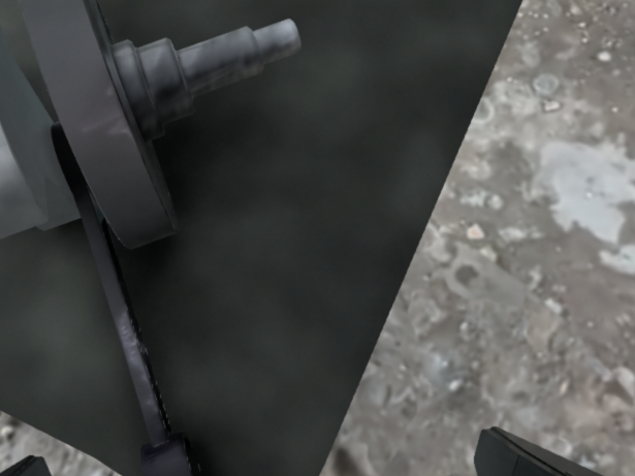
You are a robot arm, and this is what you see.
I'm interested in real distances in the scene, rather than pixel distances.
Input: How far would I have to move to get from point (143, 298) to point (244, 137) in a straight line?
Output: 76 millimeters
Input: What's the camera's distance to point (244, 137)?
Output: 281 millimeters
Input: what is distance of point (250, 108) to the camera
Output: 286 millimeters
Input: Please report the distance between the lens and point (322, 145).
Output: 281 millimeters
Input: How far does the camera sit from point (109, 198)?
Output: 197 millimeters
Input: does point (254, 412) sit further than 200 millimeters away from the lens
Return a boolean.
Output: true
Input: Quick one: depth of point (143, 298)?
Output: 259 millimeters
